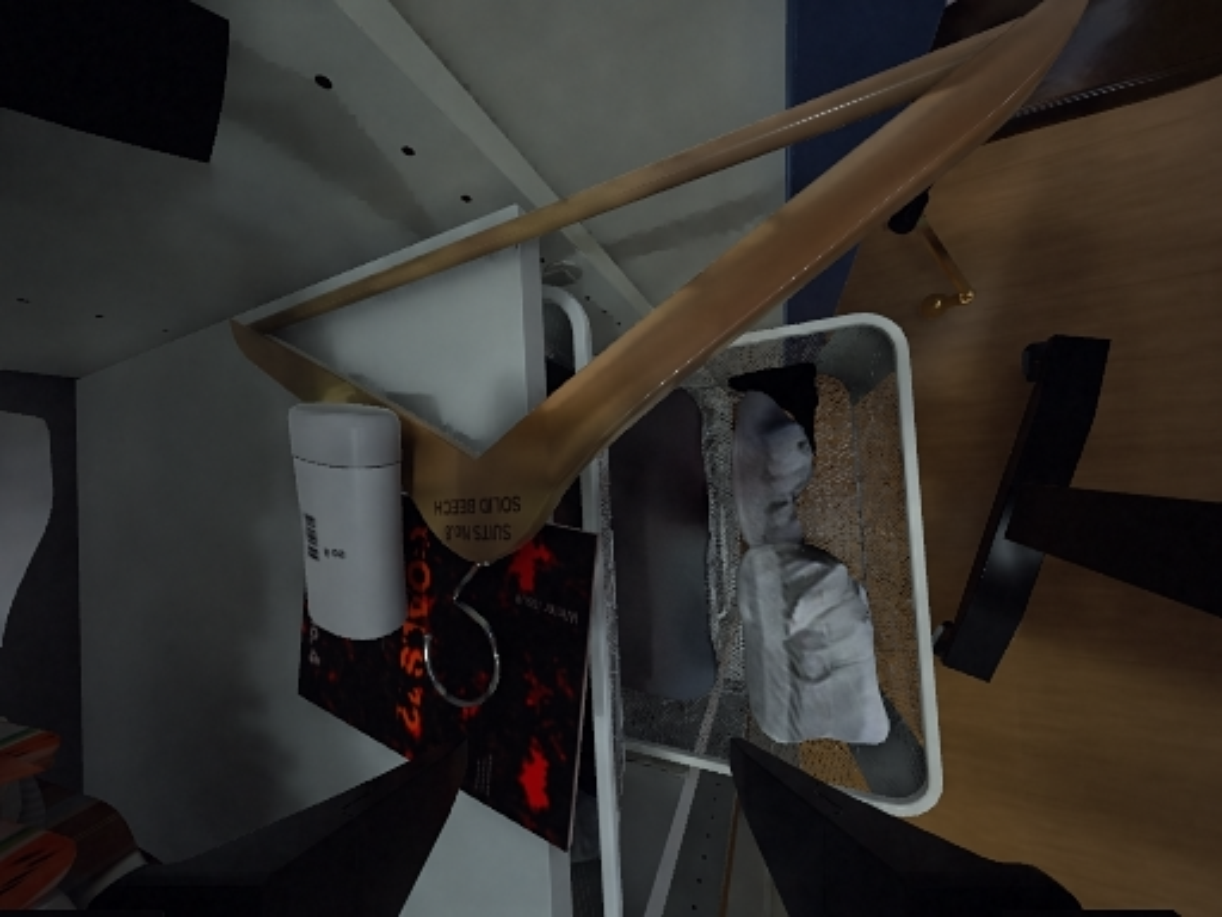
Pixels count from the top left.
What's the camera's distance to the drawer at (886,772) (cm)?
37.0 cm
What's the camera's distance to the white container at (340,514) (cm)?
17.3 cm
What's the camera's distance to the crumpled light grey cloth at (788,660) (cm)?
40.0 cm
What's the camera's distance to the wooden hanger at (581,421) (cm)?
15.8 cm
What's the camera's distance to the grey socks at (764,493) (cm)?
42.6 cm
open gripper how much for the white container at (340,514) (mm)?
47 mm
